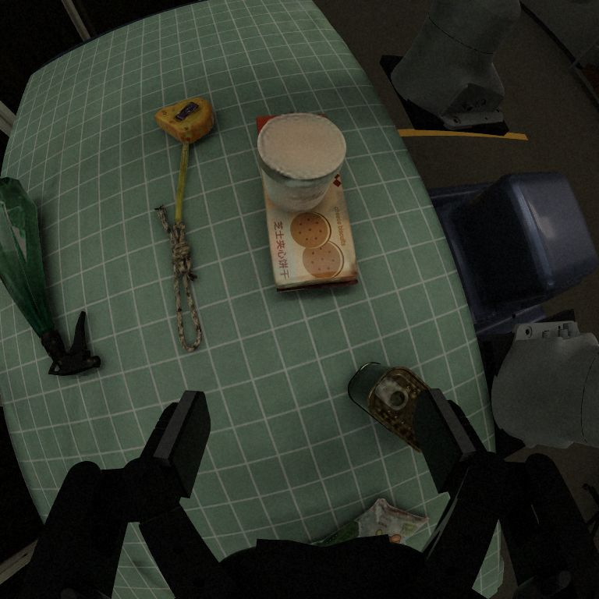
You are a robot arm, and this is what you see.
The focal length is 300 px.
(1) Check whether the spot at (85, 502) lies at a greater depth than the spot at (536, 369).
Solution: Nope
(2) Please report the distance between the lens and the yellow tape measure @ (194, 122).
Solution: Around 13.2 in
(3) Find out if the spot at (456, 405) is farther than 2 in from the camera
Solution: Yep
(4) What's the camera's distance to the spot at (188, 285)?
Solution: Around 13.2 in
